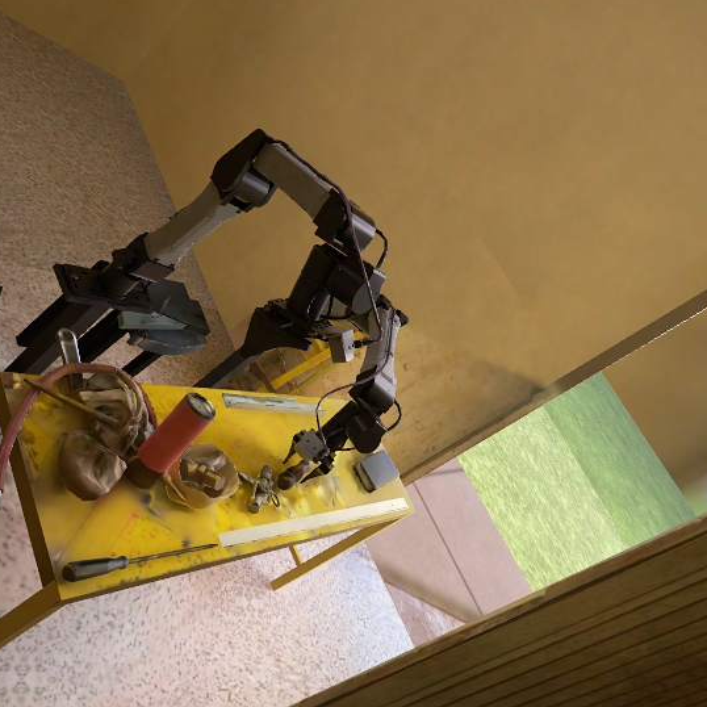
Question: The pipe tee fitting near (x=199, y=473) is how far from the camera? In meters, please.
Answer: Maybe 1.13m.

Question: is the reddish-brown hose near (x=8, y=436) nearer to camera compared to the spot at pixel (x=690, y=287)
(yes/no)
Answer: Yes.

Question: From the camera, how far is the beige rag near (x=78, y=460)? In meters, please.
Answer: The camera is 0.95m from the beige rag near (x=78, y=460).

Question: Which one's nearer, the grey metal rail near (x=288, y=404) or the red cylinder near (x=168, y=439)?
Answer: The red cylinder sits closer.

